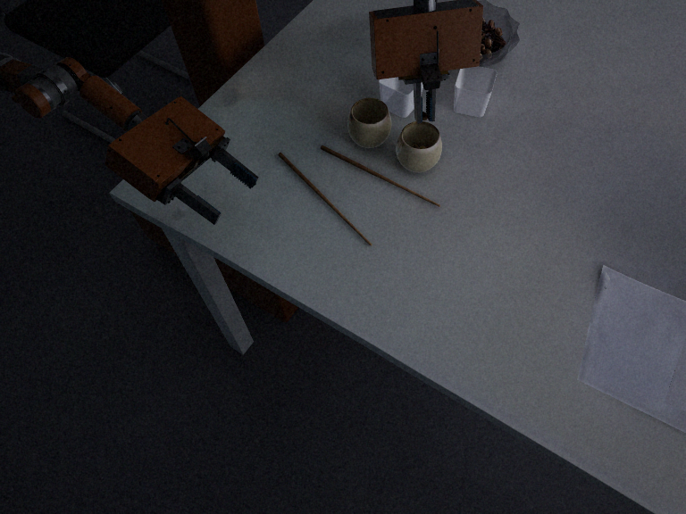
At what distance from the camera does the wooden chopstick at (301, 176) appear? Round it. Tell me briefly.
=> I'd say 96 cm.
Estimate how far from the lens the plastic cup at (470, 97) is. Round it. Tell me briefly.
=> Its depth is about 98 cm.
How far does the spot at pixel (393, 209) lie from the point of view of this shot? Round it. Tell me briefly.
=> I'd say 93 cm.
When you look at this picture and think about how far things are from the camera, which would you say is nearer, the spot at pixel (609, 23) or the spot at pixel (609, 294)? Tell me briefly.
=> The spot at pixel (609, 294) sits closer.
